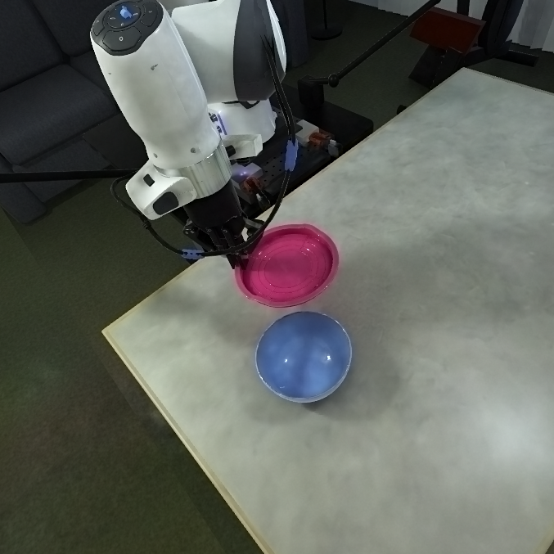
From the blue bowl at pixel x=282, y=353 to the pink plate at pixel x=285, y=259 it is 16.1 cm.
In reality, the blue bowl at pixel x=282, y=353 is 14.8 cm wide.
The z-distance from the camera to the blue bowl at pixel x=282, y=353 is 62.1 cm.
